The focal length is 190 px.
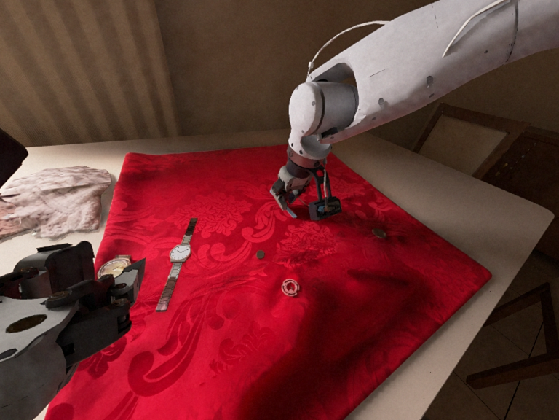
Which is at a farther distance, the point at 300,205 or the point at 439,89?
the point at 300,205

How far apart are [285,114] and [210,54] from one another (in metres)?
0.53

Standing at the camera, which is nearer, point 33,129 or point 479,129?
point 33,129

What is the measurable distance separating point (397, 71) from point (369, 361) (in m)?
0.38

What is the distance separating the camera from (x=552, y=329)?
0.71 m

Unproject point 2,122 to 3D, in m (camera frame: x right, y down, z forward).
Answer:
(-0.953, -0.299, 0.651)

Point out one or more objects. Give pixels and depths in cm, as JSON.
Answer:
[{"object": "pale rough flat slab", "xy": [60, 208], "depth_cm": 40.4}, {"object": "silver wristwatch", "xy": [183, 249], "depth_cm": 35.9}]

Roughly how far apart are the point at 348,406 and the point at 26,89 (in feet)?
3.91

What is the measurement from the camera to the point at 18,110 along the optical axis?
647mm

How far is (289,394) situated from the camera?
0.23m

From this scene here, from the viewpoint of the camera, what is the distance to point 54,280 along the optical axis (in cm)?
15.0

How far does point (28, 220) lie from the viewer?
14.37 inches

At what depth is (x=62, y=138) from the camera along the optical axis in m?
0.73

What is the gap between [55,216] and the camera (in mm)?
388

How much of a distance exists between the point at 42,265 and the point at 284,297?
0.919ft

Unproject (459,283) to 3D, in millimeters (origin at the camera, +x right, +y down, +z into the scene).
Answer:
(366, 149, 384)

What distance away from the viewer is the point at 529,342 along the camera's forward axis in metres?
1.06

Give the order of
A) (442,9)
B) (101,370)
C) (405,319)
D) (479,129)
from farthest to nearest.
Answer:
1. (479,129)
2. (405,319)
3. (101,370)
4. (442,9)
